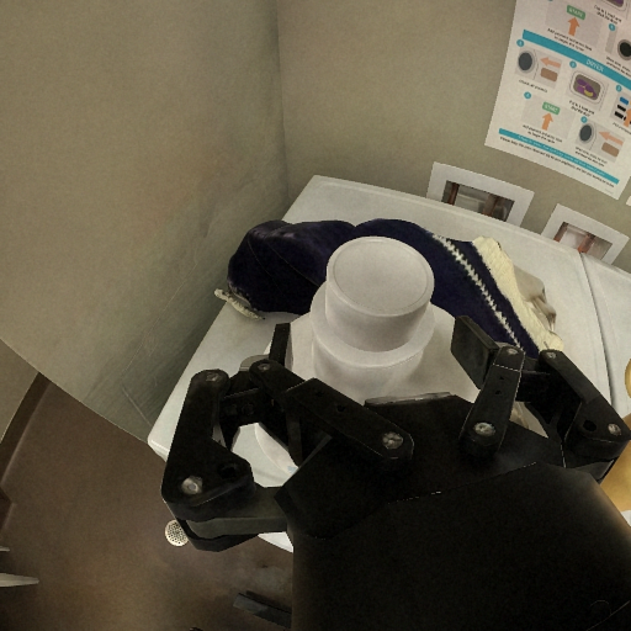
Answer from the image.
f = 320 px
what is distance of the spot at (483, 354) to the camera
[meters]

0.128 m

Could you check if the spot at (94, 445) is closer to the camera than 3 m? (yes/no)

yes

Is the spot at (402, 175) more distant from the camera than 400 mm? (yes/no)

yes

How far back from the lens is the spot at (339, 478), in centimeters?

7.2 cm

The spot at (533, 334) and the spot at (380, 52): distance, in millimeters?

640 mm

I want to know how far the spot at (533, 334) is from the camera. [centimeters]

35.0 cm

